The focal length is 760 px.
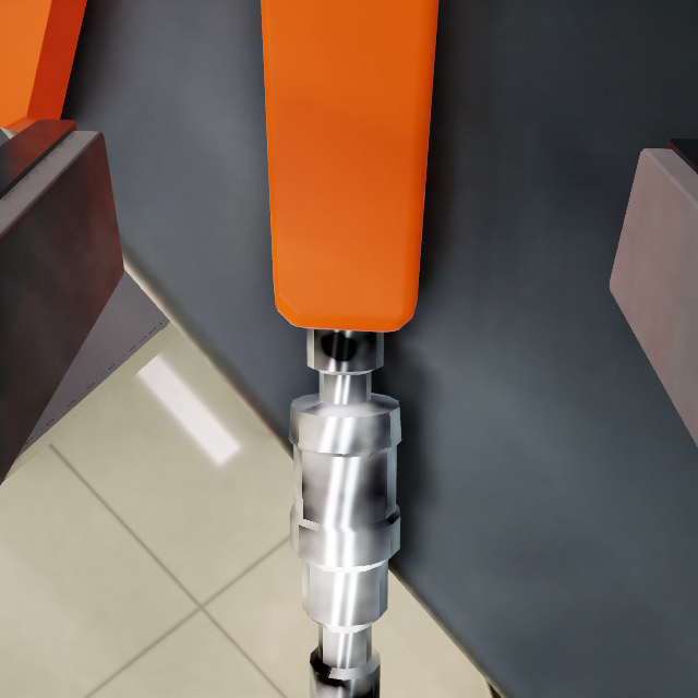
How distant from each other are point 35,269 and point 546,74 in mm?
101

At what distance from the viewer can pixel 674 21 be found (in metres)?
0.132

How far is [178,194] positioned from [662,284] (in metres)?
0.091

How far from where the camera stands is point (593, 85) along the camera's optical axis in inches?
5.27

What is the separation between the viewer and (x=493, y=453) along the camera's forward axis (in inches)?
5.74

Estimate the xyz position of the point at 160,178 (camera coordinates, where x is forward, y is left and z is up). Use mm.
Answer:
(138, 34, 31)

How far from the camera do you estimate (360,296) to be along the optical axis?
12.1 cm

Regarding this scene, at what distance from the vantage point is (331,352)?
0.126 meters

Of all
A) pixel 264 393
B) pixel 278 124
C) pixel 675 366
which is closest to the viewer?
pixel 675 366

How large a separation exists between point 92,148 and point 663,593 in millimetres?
133

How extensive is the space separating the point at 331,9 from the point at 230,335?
60 millimetres

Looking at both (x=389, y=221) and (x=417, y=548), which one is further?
(x=417, y=548)

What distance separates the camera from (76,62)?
134 mm

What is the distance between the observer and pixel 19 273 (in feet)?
0.206

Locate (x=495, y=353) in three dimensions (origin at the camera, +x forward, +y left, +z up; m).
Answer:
(0.142, -0.027, -0.001)

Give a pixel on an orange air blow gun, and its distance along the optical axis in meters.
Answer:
(369, 213), 0.118 meters

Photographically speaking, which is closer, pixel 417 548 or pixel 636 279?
pixel 636 279

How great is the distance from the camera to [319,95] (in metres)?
0.115
